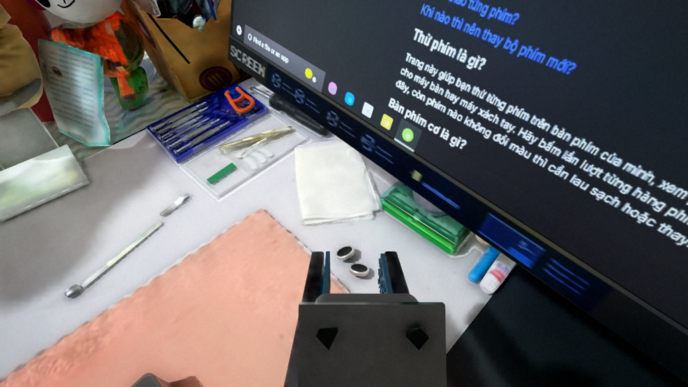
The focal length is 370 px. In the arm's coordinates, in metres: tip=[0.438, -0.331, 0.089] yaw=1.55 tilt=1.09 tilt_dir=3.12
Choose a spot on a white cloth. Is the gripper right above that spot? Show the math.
White cloth: at (320, 169)
Going straight down, the gripper lands at: (352, 344)
Offset right in the picture ≈ -0.030 m
Offset up in the picture ≈ 0.180 m
Picture right, in the arm's axes = (cos(yaw), sin(yaw)) = (cos(1.55), sin(1.55)) = (0.021, 1.000)
Picture up, in the arm's axes = (-sin(yaw), cos(yaw)) = (-1.000, 0.021)
Move = offset right × picture right + offset up × picture up = -0.030 × (0.021, 1.000) + 0.180 × (-1.000, 0.021) = (-0.181, -0.026) m
Goal = tip + move = (0.438, -0.331) + (-0.181, -0.026) = (0.257, -0.357) m
Distance to move = √((-0.181)² + (-0.026)²) = 0.183 m
Lined up (within 0.02 m)? 0.183 ≥ 0.02, so no
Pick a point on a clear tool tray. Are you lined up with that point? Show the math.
Clear tool tray: at (216, 170)
Going straight down, the gripper lands at: (352, 344)
Offset right in the picture ≈ -0.141 m
Offset up in the picture ≈ 0.181 m
Picture right, in the arm's axes = (cos(yaw), sin(yaw)) = (cos(1.55), sin(1.55)) = (0.021, 1.000)
Picture up, in the arm's axes = (-sin(yaw), cos(yaw)) = (-1.000, 0.021)
Move = offset right × picture right + offset up × picture up = -0.141 × (0.021, 1.000) + 0.181 × (-1.000, 0.021) = (-0.184, -0.137) m
Goal = tip + move = (0.438, -0.331) + (-0.184, -0.137) = (0.254, -0.468) m
Distance to move = √((-0.184)² + (-0.137)²) = 0.229 m
Lined up (within 0.02 m)? 0.229 ≥ 0.02, so no
